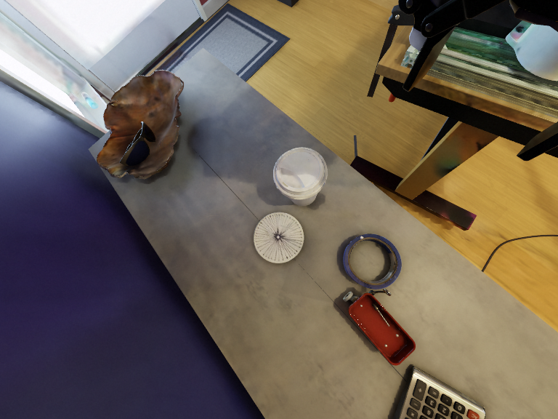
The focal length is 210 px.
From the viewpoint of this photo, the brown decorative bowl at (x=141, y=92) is 56.3 centimeters away.
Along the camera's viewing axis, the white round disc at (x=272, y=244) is 41.8 centimeters out.
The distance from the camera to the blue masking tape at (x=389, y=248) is 36.4 centimeters.
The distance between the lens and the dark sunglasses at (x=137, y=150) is 48.3 centimeters.
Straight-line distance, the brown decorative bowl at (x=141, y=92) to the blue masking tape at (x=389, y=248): 72.0 centimeters.
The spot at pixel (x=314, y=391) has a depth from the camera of 35.1 centimeters.
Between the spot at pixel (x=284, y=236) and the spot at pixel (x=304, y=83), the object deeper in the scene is the spot at pixel (x=304, y=83).
